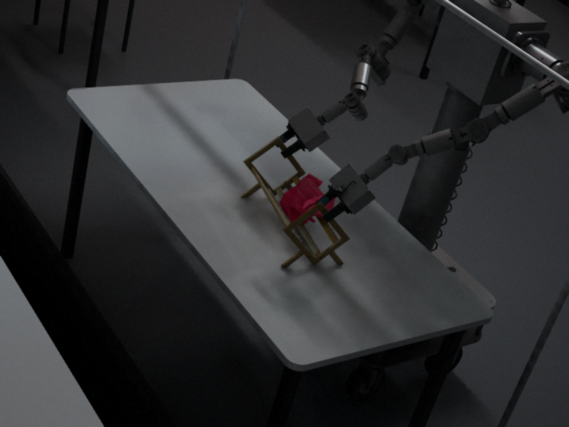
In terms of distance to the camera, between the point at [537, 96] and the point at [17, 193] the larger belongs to the point at [17, 193].
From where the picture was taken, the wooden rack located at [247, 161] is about 3.45 metres away.
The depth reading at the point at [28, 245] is 4.27 metres.
